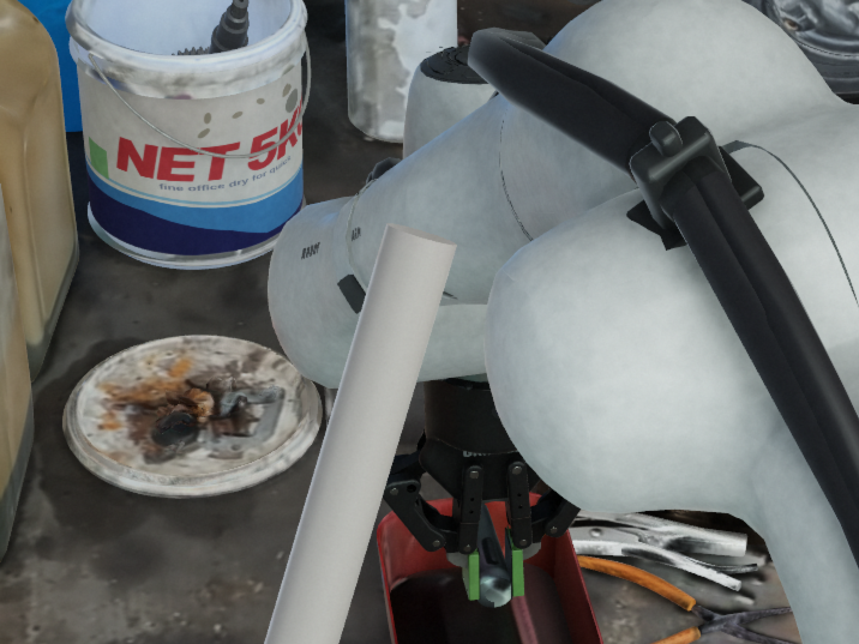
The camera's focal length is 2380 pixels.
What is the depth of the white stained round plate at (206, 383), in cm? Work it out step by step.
Actual size ≈ 18.8 cm
Edge pixels: (62, 422), (322, 409)
Size in pixels = sqrt((322 - 62)^2 + (422 - 409)^2) = 260 px
Distance = focal length * actual size / size in pixels = 2380 * 18.8 / 260 = 172.1 cm
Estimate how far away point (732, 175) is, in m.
0.783
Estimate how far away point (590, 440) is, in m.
0.773
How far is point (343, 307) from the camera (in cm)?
110.1
